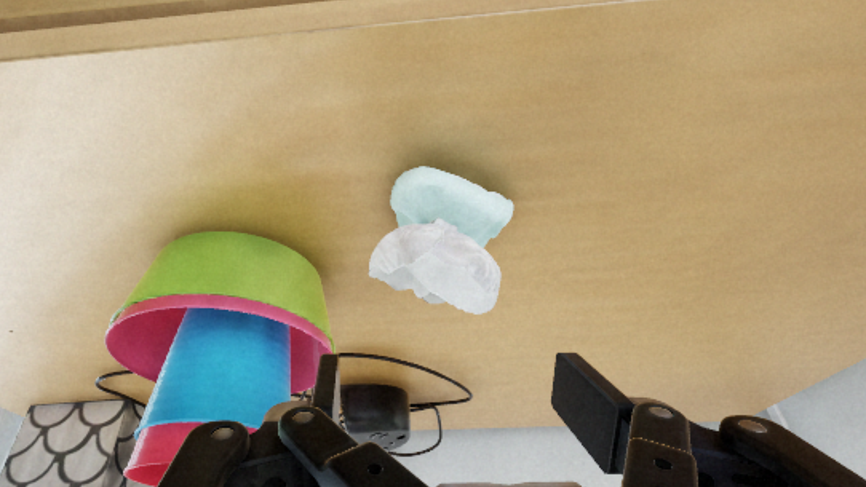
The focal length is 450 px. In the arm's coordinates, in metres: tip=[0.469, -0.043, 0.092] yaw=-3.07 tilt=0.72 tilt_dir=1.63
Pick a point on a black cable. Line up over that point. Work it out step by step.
Black cable: at (416, 406)
Where the gripper would land: (433, 287)
Error right in the picture ≈ 0.027 m, after correcting for the viewing angle (in raw pixels, the point is left of the landing spot)
Error up in the picture ≈ -0.290 m
Picture right, in the arm's axes = (cos(yaw), sin(yaw)) = (cos(-3.07), sin(-3.07)) = (-0.997, -0.072)
Picture up, in the arm's axes = (-sin(yaw), cos(yaw)) = (0.072, -0.997)
Move = error right × picture right + error up × picture up = 0.027 × (-0.997, -0.072) + (-0.290) × (0.072, -0.997) = (-0.048, 0.287) m
Target = tip + move = (0.469, -0.043) + (-0.048, 0.287) = (0.421, 0.244) m
Distance to move = √((-0.048)² + 0.287²) = 0.291 m
Already lined up (within 0.02 m)? 0.291 ≥ 0.02, so no
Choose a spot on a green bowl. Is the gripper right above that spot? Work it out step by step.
Green bowl: at (258, 267)
Where the gripper would land: (433, 287)
Error right in the picture ≈ -0.081 m
Error up in the picture ≈ -0.024 m, after correcting for the viewing angle (in raw pixels, the point is above the landing spot)
Picture right, in the arm's axes = (cos(yaw), sin(yaw)) = (cos(-3.07), sin(-3.07)) = (-0.997, -0.072)
Picture up, in the arm's axes = (-sin(yaw), cos(yaw)) = (0.072, -0.997)
Move = error right × picture right + error up × picture up = -0.081 × (-0.997, -0.072) + (-0.024) × (0.072, -0.997) = (0.079, 0.030) m
Target = tip + move = (0.469, -0.043) + (0.079, 0.030) = (0.548, -0.013) m
Distance to move = √(0.079² + 0.030²) = 0.085 m
Lined up (within 0.02 m)? 0.085 ≥ 0.02, so no
